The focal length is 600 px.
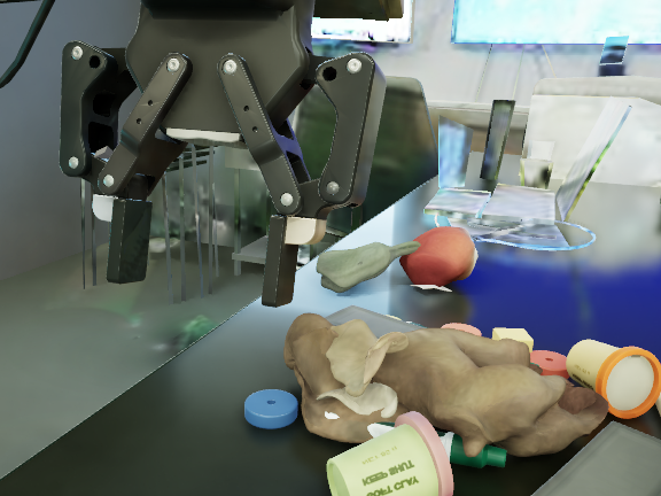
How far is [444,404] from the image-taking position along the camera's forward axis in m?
0.353

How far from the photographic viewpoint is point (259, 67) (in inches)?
9.64

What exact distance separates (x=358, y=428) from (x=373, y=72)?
0.240 m

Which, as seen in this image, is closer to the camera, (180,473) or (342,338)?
(180,473)

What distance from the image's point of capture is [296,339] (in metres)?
0.431

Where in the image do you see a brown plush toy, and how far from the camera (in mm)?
[489, 397], 363 mm

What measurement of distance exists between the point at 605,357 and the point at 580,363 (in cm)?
2.4

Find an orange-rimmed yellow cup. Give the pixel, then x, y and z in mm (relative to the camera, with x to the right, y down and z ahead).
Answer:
(624, 389), at (212, 102, 432)

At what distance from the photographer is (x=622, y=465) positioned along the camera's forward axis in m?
0.336

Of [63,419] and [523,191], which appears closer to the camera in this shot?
[523,191]

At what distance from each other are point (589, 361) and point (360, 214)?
1.346 m

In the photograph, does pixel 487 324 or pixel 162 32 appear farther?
pixel 487 324

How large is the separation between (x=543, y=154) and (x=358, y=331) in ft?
3.986

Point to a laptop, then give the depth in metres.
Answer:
(614,111), 1.045 metres

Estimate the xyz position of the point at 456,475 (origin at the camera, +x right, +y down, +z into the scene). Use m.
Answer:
(0.076, 0.138, 0.365)

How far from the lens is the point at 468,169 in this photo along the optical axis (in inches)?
63.25

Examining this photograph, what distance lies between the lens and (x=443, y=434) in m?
0.377

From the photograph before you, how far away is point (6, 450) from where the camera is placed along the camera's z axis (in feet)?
5.115

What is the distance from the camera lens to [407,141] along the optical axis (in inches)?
66.95

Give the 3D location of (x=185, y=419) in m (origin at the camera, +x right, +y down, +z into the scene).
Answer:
(-0.099, 0.117, 0.414)
